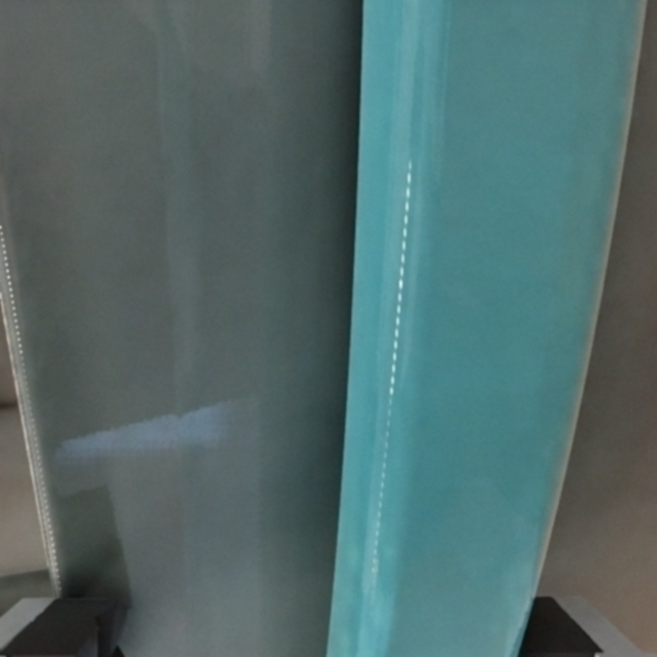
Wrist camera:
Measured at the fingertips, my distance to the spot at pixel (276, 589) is 11mm.
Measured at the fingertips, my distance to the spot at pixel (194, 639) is 22mm.
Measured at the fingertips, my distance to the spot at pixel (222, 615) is 17mm.
